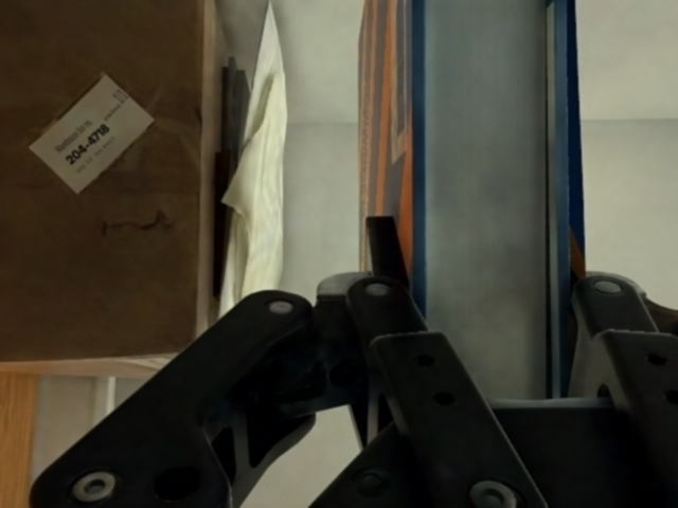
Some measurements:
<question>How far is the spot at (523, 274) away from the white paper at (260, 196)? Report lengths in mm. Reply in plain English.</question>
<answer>The vector from the spot at (523, 274) to the white paper at (260, 196) has a length of 333 millimeters.</answer>
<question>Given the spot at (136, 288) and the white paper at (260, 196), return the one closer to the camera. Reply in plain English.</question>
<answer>Of the two, the spot at (136, 288) and the white paper at (260, 196), the one nearest the camera is the spot at (136, 288).</answer>
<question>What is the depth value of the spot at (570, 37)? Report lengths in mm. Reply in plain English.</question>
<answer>Measured from the camera, the spot at (570, 37) is 134 millimeters away.</answer>
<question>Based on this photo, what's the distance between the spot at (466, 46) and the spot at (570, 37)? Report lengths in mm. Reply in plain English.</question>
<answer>The distance of the spot at (466, 46) from the spot at (570, 37) is about 21 millimeters.</answer>
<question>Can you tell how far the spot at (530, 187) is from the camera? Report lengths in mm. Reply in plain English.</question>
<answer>Relative to the camera, the spot at (530, 187) sits at a depth of 134 millimeters.</answer>
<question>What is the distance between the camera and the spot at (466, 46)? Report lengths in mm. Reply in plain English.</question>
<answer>As far as I can tell, the spot at (466, 46) is 132 millimeters from the camera.</answer>
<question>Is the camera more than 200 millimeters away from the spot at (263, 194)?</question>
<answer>yep</answer>
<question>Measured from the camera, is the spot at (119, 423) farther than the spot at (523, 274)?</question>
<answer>nope</answer>
